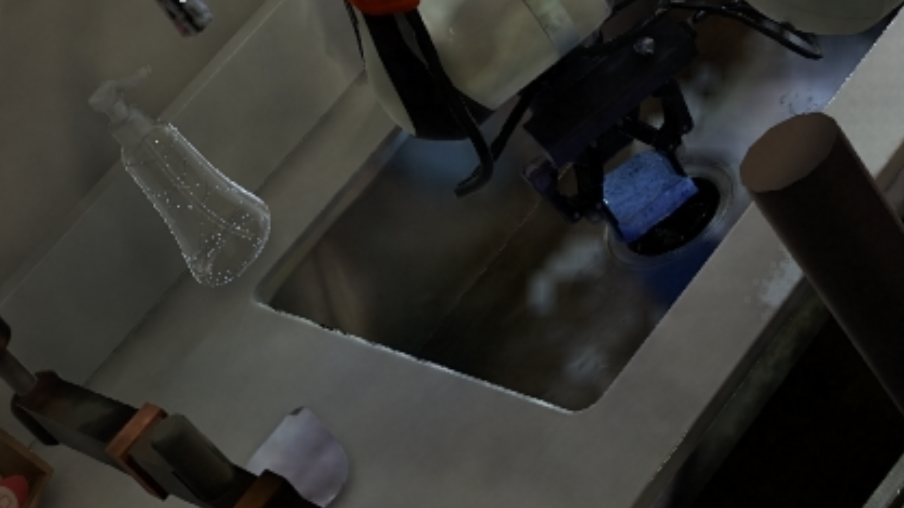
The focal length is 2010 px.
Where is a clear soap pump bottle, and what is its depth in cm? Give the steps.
Position in the image: (191, 195)
Edges: (152, 119), (247, 268)
Size in pixels = √((247 - 152)² + (268 - 119)²) = 177 px
Actual size ≈ 14.1 cm
Distance from the camera = focal length × actual size / size in pixels = 2010 × 14.1 / 177 = 160.1 cm
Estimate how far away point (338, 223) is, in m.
1.628
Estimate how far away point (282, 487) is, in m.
0.874
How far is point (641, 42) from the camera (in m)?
1.454
